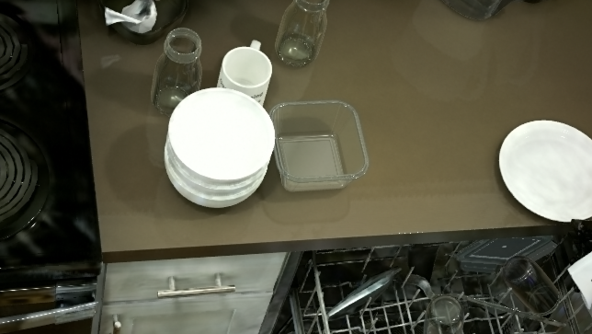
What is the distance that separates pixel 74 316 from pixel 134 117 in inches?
13.43

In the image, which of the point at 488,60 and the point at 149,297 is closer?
the point at 149,297

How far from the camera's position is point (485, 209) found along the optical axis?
2.105m

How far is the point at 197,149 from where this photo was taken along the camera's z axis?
1975 millimetres

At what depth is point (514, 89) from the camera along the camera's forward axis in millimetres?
2250

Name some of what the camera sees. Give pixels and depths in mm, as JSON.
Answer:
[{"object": "white plate", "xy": [570, 161], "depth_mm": 2179}, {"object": "clear container", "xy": [335, 154], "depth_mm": 2100}, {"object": "glass bottle", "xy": [176, 75], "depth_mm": 1990}]

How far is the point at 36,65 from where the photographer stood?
208.6 cm

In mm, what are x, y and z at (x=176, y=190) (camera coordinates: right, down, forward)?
(-191, 37, 2016)

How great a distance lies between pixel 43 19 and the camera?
7.016ft

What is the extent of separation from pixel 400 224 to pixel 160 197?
0.390 meters

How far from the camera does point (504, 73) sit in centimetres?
226.6

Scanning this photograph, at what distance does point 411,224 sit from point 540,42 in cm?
48.7

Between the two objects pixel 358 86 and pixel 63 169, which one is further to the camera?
pixel 358 86

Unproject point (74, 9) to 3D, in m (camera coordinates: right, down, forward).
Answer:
(-0.378, -0.267, 2.155)

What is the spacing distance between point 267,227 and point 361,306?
1.246 ft

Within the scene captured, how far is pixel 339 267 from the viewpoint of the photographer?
282.6 cm

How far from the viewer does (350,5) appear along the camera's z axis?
2284mm

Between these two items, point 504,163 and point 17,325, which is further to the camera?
point 504,163
